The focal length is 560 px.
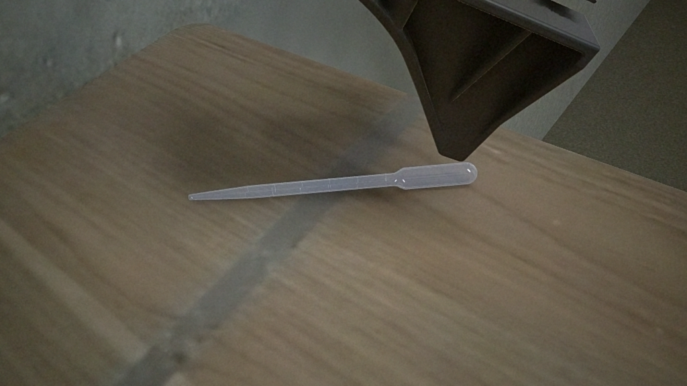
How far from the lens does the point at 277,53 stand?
0.403m

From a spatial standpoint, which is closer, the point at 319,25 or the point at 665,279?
the point at 665,279

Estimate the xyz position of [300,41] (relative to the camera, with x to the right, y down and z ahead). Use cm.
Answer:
(-4.5, -15.8, 58.8)

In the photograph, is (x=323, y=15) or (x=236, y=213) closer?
(x=236, y=213)

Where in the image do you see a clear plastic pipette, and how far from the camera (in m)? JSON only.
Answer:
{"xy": [462, 173], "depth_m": 0.284}

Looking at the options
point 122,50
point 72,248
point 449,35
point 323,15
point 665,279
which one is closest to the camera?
point 449,35

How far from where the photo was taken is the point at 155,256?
285mm

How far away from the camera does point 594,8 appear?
143.3 centimetres

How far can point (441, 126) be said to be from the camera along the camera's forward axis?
8.90 inches

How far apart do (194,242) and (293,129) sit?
0.312 feet

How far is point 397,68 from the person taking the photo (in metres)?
0.769

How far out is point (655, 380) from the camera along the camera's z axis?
0.698 ft

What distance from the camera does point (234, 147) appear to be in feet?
1.108

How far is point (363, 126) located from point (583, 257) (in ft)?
0.473

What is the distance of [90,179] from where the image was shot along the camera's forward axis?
0.333 meters

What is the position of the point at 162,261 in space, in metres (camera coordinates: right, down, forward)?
(-0.091, 0.035, 0.283)

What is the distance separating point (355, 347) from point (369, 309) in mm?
19
